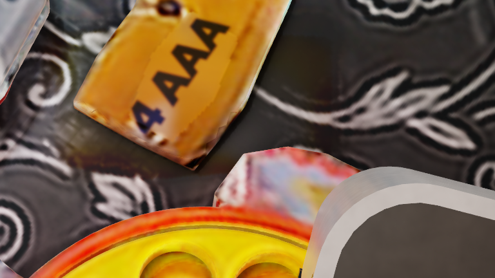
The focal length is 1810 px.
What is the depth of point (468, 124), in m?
0.559
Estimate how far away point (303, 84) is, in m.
0.560
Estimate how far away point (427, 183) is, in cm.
33.4
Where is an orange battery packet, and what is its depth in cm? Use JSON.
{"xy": [176, 114], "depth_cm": 54.6}
